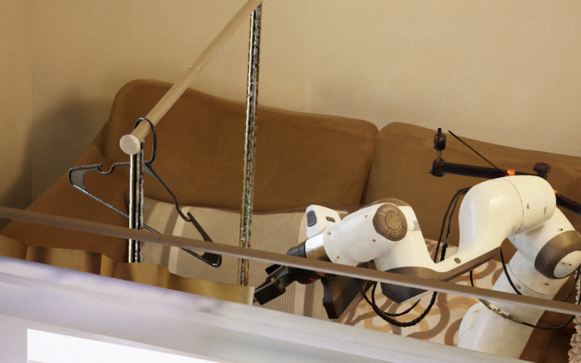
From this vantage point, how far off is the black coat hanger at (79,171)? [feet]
The depth is 13.6 feet.
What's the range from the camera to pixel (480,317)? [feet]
I'd estimate 14.1 feet.
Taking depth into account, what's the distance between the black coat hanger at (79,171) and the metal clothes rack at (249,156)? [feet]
2.0 feet
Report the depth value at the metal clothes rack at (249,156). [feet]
15.4 feet from the camera.
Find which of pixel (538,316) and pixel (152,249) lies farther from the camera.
Pixel (152,249) is the more distant one.
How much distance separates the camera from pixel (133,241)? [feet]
Its depth is about 13.2 feet.
